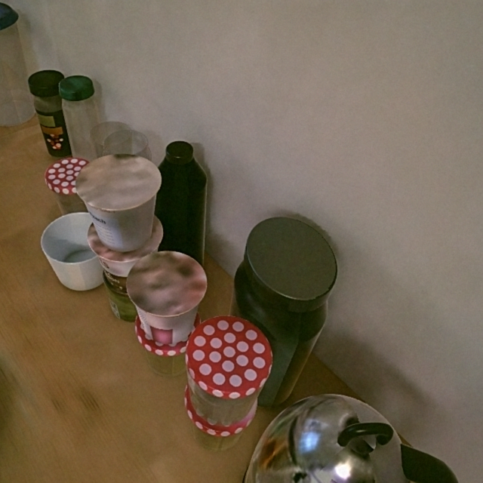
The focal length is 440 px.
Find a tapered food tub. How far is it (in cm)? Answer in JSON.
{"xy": [105, 186], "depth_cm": 46.6}
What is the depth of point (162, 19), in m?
0.526
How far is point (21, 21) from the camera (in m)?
0.919
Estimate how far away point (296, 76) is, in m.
0.404
